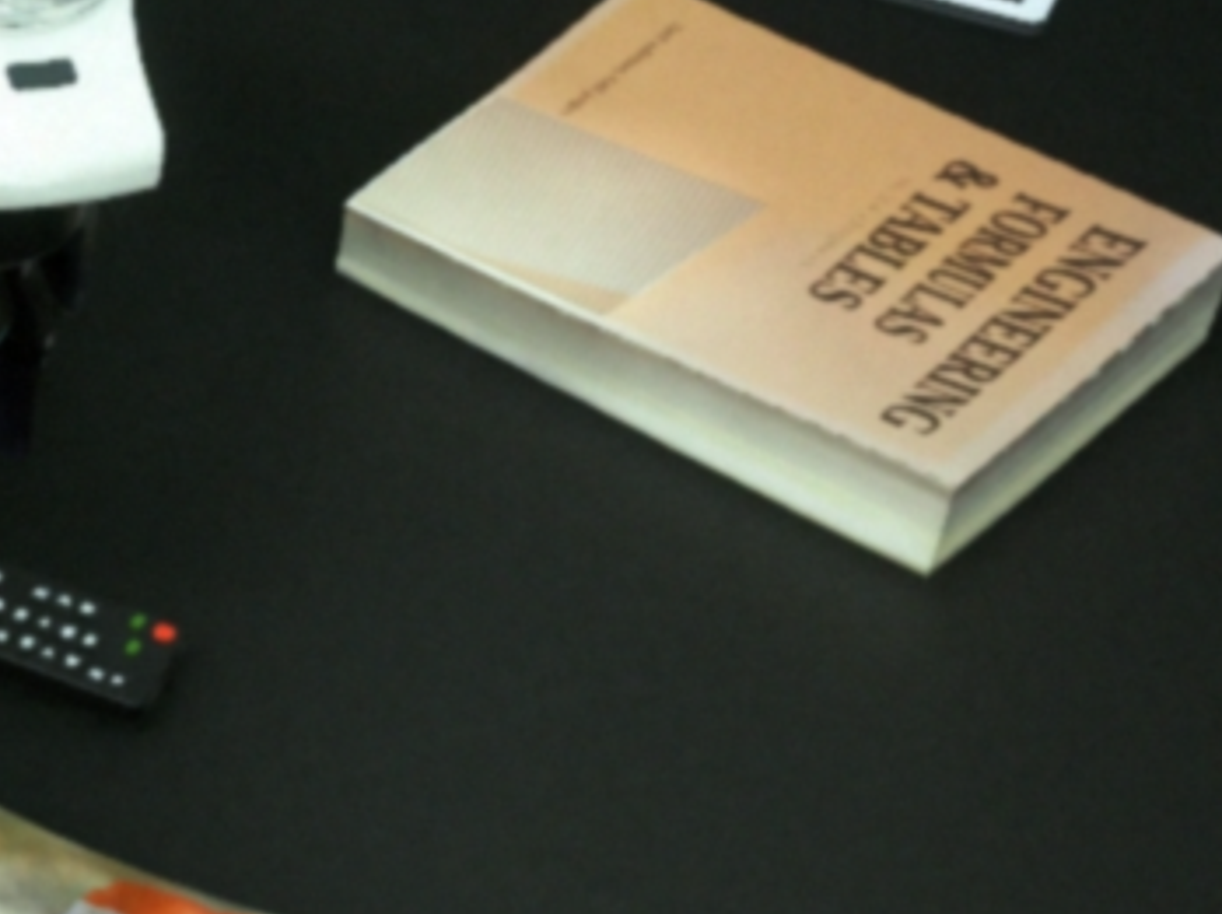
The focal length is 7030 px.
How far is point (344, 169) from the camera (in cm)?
246.7
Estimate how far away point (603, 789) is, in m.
2.210
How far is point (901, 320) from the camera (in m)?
2.350
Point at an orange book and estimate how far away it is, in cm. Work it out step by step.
Pixel: (674, 166)
Opposite edges: (452, 119), (1109, 422)
Size in the image = sqrt((1109 - 452)**2 + (422 - 119)**2) = 724 px
True size ~ 25.0 cm
Distance from the camera = focal length * true size / size in the image = 7030 * 25.0 / 724 = 242.7 cm
